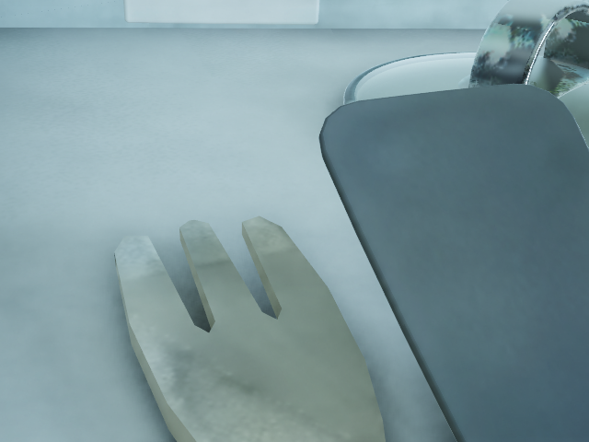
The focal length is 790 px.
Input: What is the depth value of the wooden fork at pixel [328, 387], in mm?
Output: 189
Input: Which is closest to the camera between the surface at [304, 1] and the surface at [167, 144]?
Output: surface at [167, 144]
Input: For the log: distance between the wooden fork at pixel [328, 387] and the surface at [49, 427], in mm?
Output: 67
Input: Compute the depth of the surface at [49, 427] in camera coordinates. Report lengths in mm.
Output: 188
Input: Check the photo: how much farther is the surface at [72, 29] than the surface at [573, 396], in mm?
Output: 310
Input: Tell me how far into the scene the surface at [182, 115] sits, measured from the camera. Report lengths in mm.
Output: 368
